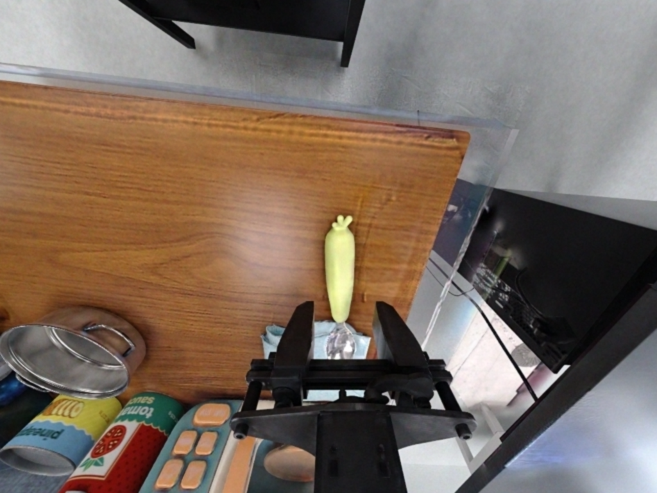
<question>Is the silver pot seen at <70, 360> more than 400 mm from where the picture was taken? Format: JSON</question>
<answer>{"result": false}</answer>
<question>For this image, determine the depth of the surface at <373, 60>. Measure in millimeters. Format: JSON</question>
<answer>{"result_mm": 644}</answer>
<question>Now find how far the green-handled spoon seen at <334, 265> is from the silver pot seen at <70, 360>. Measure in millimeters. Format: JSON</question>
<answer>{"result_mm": 296}</answer>
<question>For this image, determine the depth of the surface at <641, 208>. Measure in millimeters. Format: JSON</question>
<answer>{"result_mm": 324}</answer>
